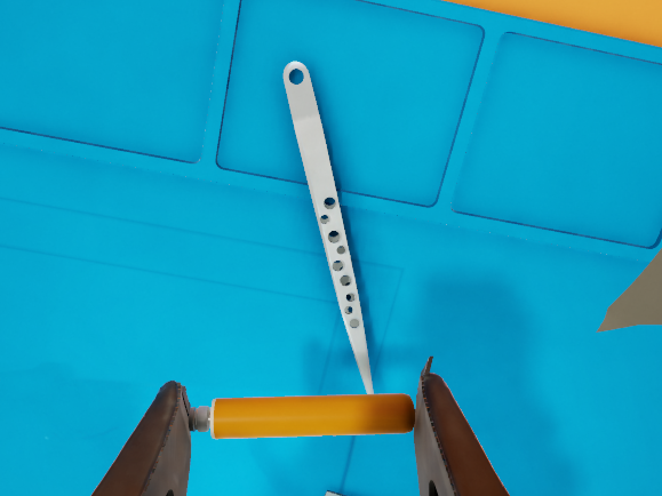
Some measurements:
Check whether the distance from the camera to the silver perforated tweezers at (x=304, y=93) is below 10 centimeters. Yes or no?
No
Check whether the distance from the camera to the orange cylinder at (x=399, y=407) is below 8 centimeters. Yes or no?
No
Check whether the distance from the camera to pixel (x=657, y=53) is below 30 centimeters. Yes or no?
Yes
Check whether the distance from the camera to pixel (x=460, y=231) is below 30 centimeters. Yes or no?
Yes
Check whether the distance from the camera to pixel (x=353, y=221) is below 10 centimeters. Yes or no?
No
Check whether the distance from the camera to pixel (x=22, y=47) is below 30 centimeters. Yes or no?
Yes
